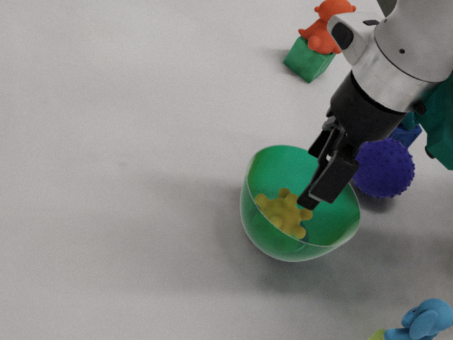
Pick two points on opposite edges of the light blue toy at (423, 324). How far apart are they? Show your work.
True size: about 3.9 cm
Edges: (412, 308), (433, 338)
Size in the image = sqrt((433 - 412)^2 + (338 - 308)^2) = 37 px
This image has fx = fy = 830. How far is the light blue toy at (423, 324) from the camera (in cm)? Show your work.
Distance from the camera = focal length * true size / size in the image = 830 * 3.9 / 37 = 87.5 cm
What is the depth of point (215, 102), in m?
1.172
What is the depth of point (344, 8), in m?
1.210
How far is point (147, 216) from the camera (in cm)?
99.1
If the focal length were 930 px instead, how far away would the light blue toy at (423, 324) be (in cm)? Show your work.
Distance from the camera = focal length * true size / size in the image = 930 * 3.9 / 37 = 98.0 cm
